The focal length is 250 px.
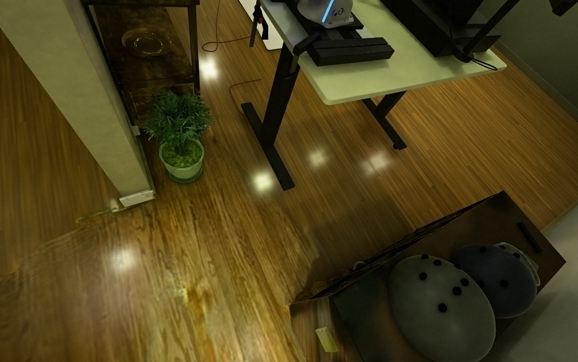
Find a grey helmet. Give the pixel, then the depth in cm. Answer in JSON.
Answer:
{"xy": [419, 307], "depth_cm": 63.5}

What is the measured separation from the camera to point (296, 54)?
79.4 cm

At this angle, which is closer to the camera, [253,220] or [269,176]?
[253,220]

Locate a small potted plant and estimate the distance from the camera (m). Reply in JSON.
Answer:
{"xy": [181, 163], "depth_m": 1.192}

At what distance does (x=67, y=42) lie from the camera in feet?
1.77

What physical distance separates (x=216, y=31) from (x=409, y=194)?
1961mm

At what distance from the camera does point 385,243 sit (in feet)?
4.83

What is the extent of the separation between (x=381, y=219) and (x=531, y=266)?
2.362 ft

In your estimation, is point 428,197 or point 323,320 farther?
point 428,197

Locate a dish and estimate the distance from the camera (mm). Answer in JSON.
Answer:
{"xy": [132, 43], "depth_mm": 1127}

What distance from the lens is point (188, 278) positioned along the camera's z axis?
1112 millimetres

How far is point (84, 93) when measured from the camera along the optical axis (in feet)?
2.14

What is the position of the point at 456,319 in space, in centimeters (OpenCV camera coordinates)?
(40.6, 33.5, 59.4)

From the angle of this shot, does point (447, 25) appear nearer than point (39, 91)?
Yes

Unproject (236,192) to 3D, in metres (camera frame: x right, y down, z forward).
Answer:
(-0.292, 0.065, 1.376)

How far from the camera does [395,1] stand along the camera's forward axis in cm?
119.8

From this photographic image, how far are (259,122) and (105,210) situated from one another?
3.097ft

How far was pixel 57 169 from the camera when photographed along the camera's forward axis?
46.65 inches

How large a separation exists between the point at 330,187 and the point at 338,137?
437 millimetres

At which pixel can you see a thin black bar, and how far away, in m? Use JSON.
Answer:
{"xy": [526, 231], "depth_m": 1.009}

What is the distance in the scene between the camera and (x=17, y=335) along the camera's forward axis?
885 mm
